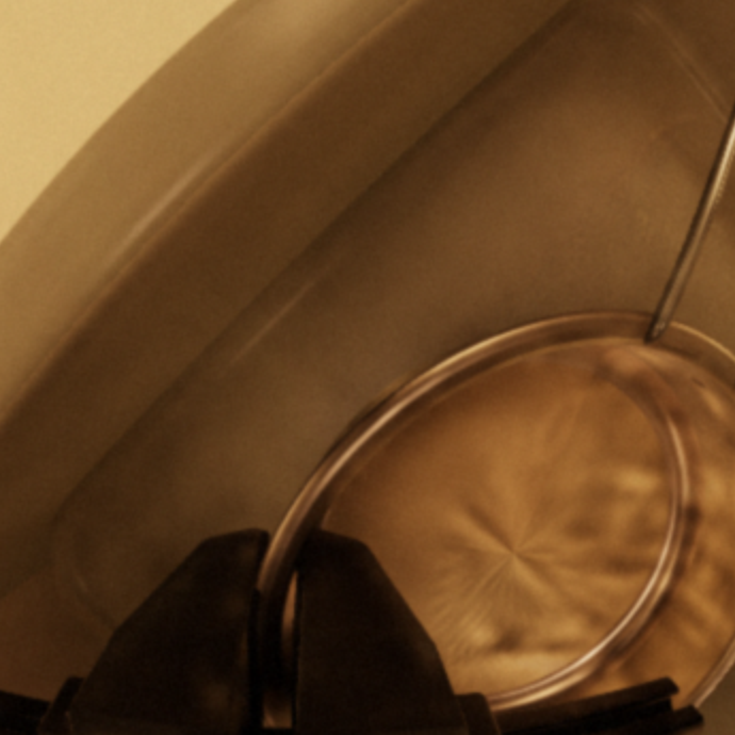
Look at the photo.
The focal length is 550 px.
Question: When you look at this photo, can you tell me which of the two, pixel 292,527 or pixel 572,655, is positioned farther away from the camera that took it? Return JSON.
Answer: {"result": "pixel 572,655"}

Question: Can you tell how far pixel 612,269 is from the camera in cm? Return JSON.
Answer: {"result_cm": 12.0}

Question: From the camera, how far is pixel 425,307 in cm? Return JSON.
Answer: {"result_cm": 11.6}

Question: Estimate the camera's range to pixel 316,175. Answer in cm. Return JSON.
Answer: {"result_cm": 7.0}

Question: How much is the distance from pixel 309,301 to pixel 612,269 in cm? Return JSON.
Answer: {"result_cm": 7.1}

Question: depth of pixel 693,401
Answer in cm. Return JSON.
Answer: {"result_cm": 9.2}

